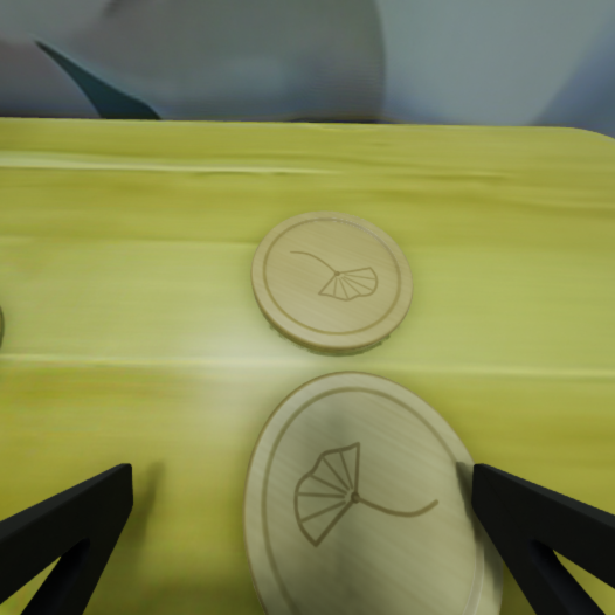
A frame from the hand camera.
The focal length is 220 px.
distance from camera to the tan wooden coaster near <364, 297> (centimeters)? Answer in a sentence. The distance from the camera to the tan wooden coaster near <364, 297> is 10.4 centimeters.
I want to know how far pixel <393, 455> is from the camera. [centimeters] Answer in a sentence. Looking through the camera, pixel <393, 455> is about 8.2 centimeters away.
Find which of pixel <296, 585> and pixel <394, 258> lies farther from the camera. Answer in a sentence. Between pixel <296, 585> and pixel <394, 258>, the one lying at greater depth is pixel <394, 258>.
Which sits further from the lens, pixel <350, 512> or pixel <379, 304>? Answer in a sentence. Of the two, pixel <379, 304> and pixel <350, 512>, the farther is pixel <379, 304>.
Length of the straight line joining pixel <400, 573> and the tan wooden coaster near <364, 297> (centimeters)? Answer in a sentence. The distance of pixel <400, 573> from the tan wooden coaster near <364, 297> is about 8.6 centimeters.
